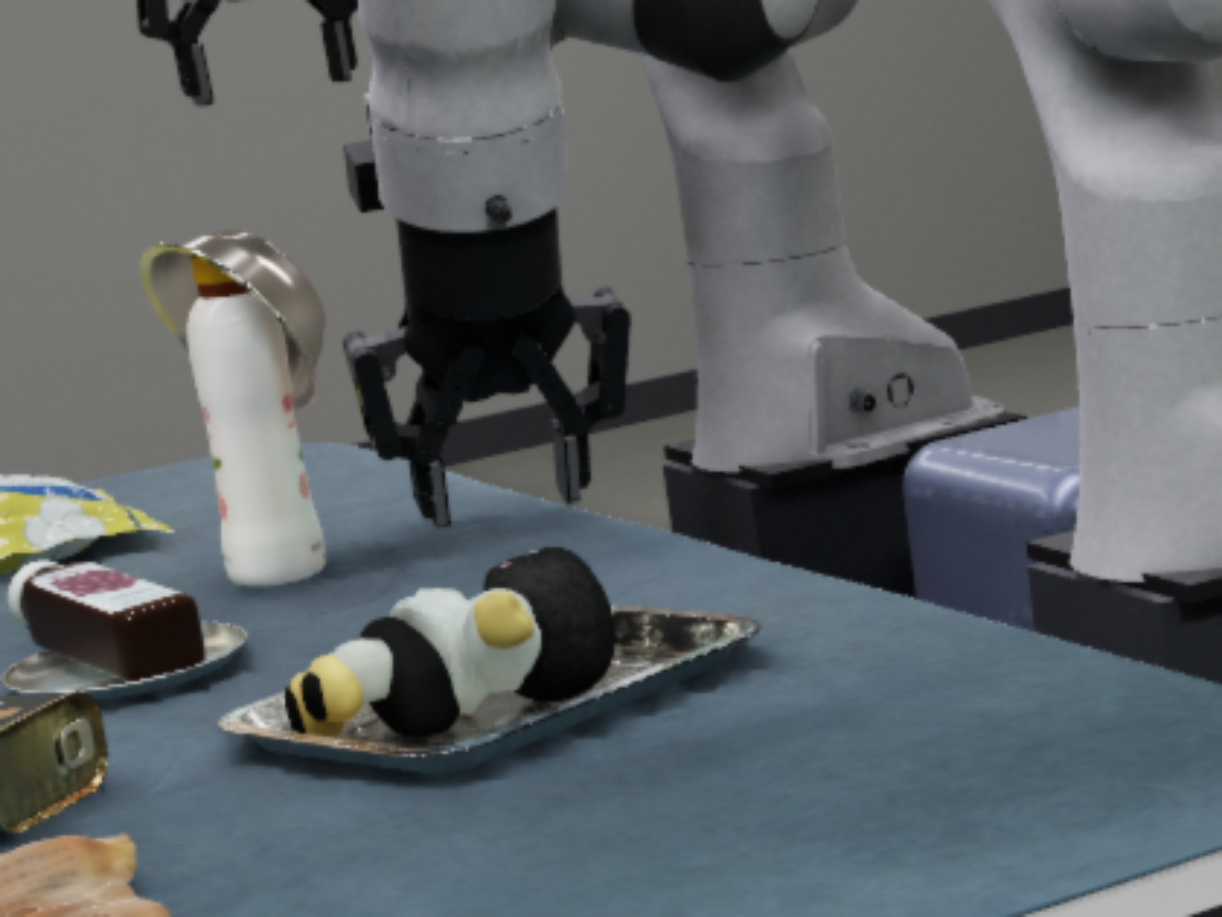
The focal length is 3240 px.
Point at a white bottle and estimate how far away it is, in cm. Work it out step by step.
Pixel: (248, 438)
Opposite edges: (228, 282), (279, 584)
Apparent span = sqrt((279 - 228)^2 + (584 - 282)^2) = 306 px
True span ≈ 19.1 cm
Distance from the camera = focal length * true span / apparent span = 3240 * 19.1 / 306 = 202.2 cm
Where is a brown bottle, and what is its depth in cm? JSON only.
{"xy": [132, 618], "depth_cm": 181.8}
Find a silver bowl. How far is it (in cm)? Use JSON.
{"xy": [164, 275], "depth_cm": 206.6}
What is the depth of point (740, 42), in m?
1.464
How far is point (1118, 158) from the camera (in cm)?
175.6
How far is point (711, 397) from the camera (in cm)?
223.9
